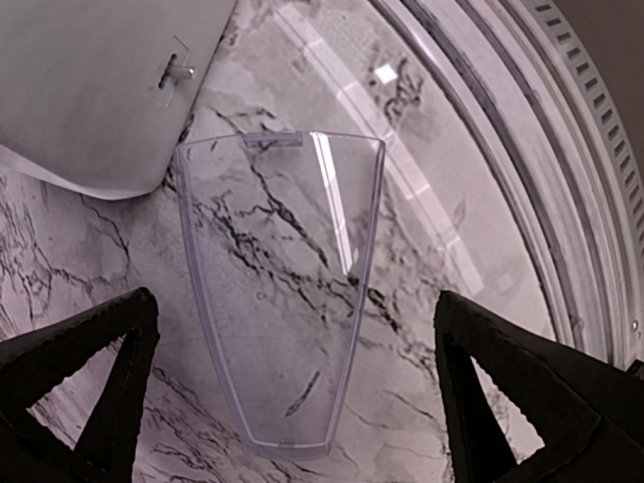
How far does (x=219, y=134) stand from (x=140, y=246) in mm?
59

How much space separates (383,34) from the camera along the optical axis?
0.348ft

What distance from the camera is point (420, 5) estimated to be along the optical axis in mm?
107

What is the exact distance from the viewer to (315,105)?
109 mm

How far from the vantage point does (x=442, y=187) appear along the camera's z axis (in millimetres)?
112

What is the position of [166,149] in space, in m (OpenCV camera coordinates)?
(-0.061, -0.036, 0.102)

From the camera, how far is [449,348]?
3.02 inches

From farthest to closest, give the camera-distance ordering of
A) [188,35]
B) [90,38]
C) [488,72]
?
[488,72] → [188,35] → [90,38]

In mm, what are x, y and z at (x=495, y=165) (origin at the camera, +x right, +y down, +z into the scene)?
(75, -33, 112)

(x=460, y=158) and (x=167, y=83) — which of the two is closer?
(x=167, y=83)

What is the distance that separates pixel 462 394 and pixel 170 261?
11.6 cm

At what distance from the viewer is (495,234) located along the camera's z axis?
0.12m

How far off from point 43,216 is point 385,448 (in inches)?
8.51

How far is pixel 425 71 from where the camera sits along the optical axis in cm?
10.8

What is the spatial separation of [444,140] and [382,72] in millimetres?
38

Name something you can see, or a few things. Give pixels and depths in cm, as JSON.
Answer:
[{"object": "clear metronome cover", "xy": [283, 192], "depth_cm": 9.2}]

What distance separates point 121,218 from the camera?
111 millimetres

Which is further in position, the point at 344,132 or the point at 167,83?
the point at 344,132
